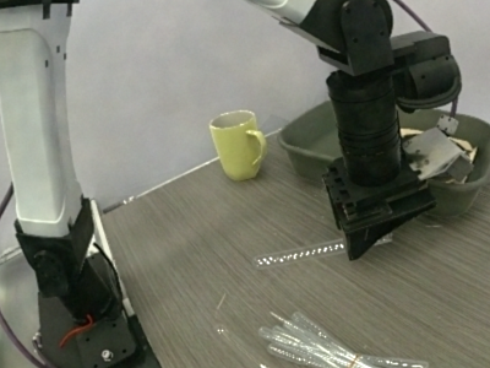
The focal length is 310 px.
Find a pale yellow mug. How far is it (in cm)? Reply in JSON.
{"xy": [233, 135], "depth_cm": 49.6}
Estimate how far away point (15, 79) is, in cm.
16.1
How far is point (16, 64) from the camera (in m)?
0.15
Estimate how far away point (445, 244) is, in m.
0.37
